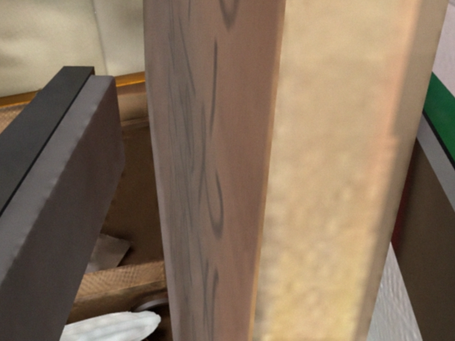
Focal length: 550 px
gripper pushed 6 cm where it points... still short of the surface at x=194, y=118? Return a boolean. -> false
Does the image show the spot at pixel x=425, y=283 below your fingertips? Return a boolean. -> true
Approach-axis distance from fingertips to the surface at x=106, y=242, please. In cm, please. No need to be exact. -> 31
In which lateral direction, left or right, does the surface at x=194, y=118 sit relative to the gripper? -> left
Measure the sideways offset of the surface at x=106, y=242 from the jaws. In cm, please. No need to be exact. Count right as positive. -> -13
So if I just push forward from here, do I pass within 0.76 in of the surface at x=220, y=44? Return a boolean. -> true
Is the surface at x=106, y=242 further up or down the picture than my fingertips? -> down
